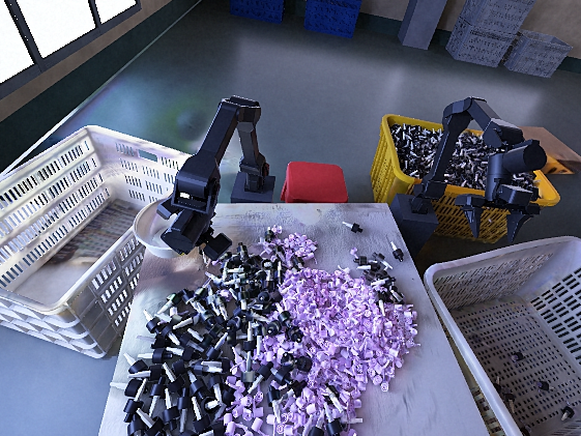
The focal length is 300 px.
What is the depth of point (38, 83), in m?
1.583
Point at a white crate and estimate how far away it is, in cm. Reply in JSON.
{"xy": [67, 282], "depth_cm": 113.5}
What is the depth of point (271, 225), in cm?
98.1
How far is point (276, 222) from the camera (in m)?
0.993
